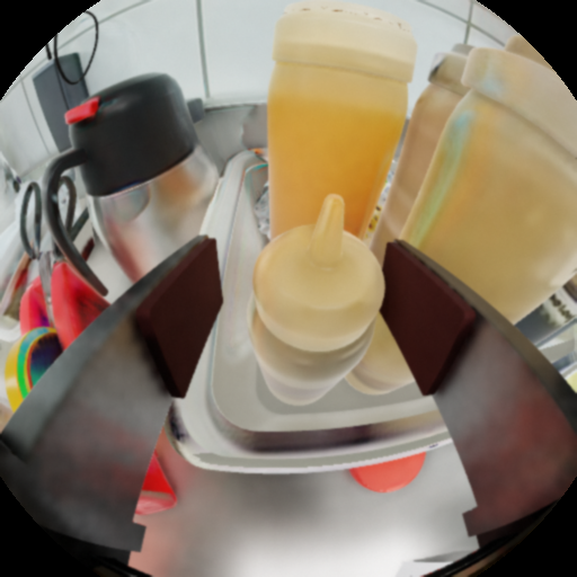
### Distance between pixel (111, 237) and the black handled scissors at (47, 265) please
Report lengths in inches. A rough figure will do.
3 in

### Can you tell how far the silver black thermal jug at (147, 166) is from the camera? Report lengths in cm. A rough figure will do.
12 cm

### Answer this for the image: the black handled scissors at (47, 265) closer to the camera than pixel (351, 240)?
No

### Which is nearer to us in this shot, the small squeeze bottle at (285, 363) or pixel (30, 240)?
The small squeeze bottle at (285, 363)

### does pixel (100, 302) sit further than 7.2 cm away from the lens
Yes

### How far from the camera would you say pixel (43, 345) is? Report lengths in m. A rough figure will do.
0.09 m

